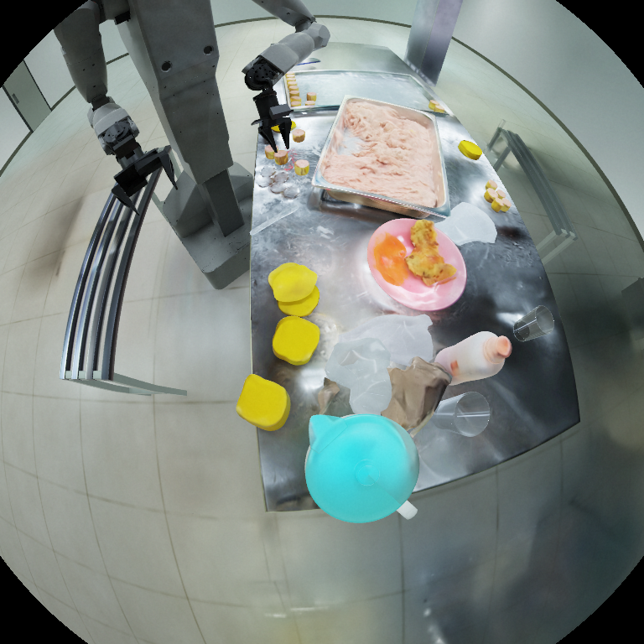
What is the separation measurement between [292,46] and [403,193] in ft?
1.811

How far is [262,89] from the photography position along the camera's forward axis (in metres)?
0.516

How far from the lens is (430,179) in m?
0.635

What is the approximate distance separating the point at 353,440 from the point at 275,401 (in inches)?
7.11

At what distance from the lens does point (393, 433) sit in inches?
11.86

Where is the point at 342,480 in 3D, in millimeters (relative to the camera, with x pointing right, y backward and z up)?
(24, -278, -182)

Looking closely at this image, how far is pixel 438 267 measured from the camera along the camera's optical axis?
1.752 ft

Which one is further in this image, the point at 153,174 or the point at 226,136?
the point at 153,174

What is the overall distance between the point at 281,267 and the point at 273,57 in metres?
0.570

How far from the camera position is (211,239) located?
122.9 centimetres

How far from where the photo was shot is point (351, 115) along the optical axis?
69.3cm

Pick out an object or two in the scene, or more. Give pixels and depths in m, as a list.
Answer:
- translucent plastic bag (354,366): 0.413 m
- slatted bench (91,376): 0.638 m
- jug turquoise lid (374,469): 0.267 m
- drinking glass (534,328): 0.457 m
- pink plate (397,283): 0.547 m

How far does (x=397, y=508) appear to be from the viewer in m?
0.270

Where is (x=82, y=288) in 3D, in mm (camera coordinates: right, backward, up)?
(-907, -755, 126)

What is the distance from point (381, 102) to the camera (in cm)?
70.8

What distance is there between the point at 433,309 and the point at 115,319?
911 mm

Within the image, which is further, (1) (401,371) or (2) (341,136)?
(2) (341,136)

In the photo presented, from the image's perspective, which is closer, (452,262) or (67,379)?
(452,262)
